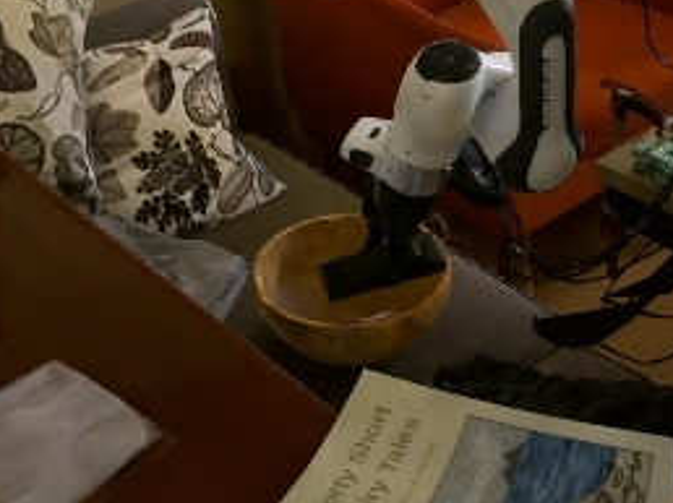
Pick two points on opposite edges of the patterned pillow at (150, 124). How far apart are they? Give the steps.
Actual size ≈ 34.2 cm
Edge pixels: (116, 44), (196, 231)
Apparent size = √((196 − 116)² + (231 − 44)²) = 203 px
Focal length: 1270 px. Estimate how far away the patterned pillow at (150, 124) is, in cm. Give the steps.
Depth = focal length × actual size ÷ apparent size = 1270 × 34.2 ÷ 203 = 214.0 cm
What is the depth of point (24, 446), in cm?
79.1
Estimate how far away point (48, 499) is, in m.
0.754
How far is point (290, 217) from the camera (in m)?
2.117
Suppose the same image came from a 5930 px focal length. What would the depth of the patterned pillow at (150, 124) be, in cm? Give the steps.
Depth = focal length × actual size ÷ apparent size = 5930 × 34.2 ÷ 203 = 999.0 cm
